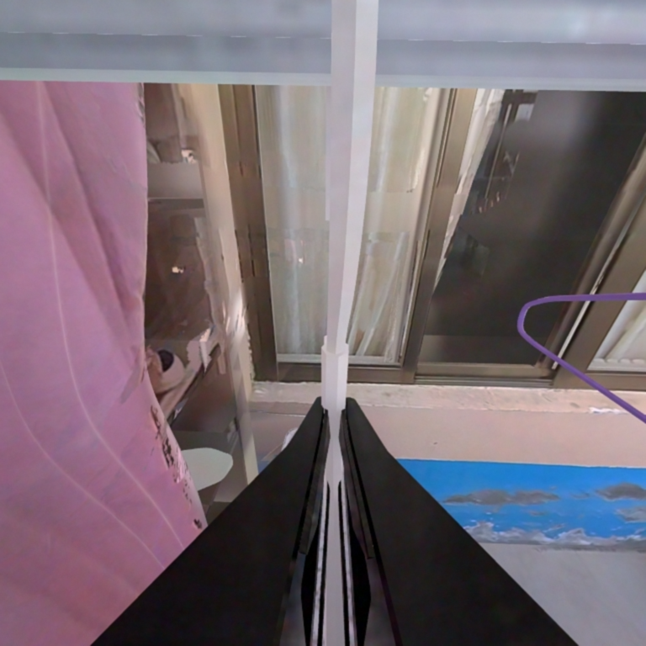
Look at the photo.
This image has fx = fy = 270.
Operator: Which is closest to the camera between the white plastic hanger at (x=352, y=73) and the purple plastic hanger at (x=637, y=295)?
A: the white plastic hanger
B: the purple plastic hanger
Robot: A
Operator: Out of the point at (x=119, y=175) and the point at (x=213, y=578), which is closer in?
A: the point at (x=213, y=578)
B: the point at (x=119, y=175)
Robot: A
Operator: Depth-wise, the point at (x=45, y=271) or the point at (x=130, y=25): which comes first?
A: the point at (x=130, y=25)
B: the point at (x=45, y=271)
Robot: A
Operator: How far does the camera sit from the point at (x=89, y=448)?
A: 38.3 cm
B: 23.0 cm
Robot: B
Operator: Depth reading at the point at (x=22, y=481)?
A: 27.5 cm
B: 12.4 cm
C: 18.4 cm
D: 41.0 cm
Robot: C
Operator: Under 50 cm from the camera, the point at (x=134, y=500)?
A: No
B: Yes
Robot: B
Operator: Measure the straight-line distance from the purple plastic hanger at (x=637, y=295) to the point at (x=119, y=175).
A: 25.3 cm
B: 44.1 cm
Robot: B
